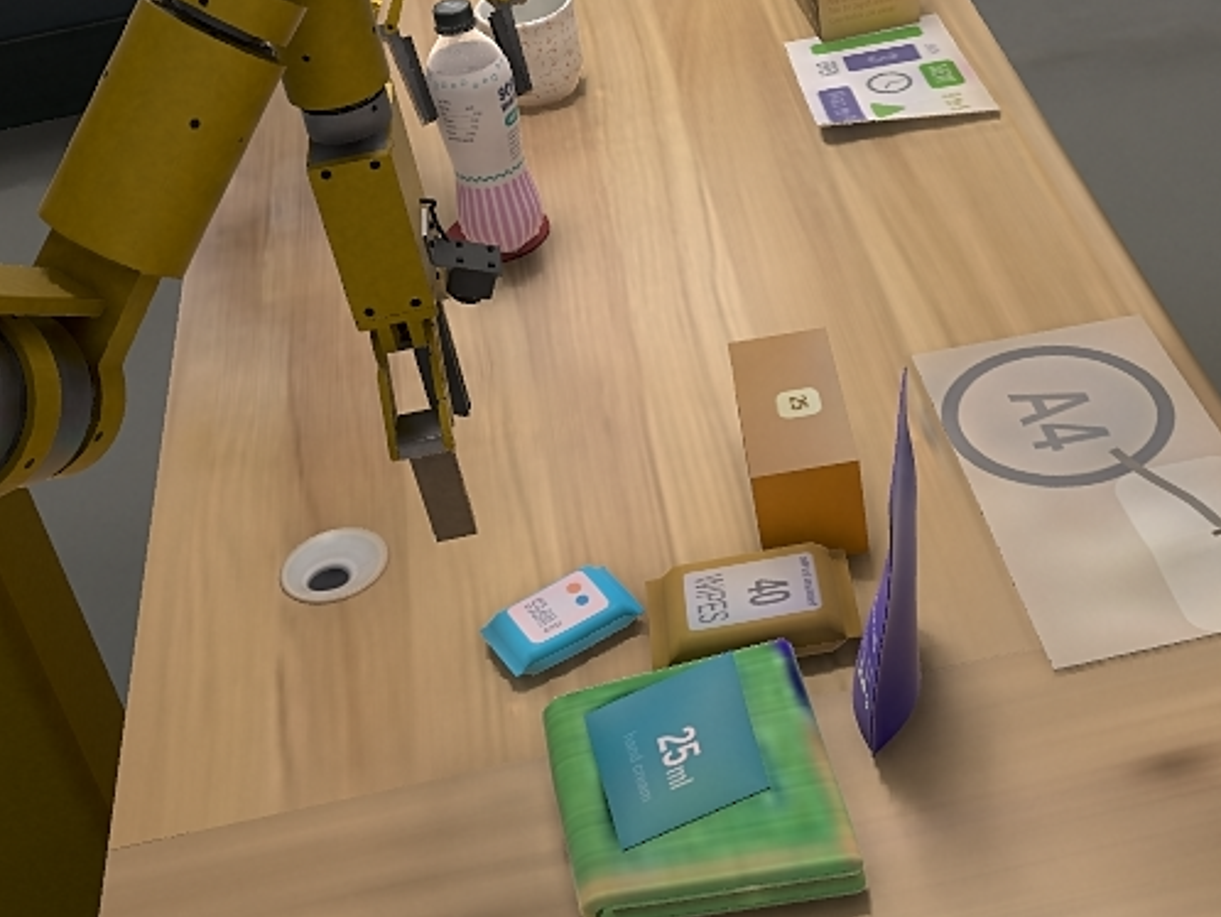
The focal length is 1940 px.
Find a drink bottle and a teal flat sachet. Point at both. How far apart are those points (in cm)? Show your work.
Drink bottle: pixel (467, 136), depth ≈ 151.7 cm
Teal flat sachet: pixel (646, 776), depth ≈ 108.7 cm
Difference across the image ≈ 43.2 cm
Depth difference = 151.7 - 108.7 = 43.0 cm
Straight-line distance = √(difference across the image² + depth difference²) = √(43.2² + 43.0²) = 61.0 cm
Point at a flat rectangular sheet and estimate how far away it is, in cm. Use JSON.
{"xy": [1102, 513], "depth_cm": 127.0}
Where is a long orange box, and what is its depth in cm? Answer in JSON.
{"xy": [817, 462], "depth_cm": 122.8}
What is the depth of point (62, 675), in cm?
164.7
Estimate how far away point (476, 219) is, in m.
1.563
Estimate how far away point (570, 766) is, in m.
1.108
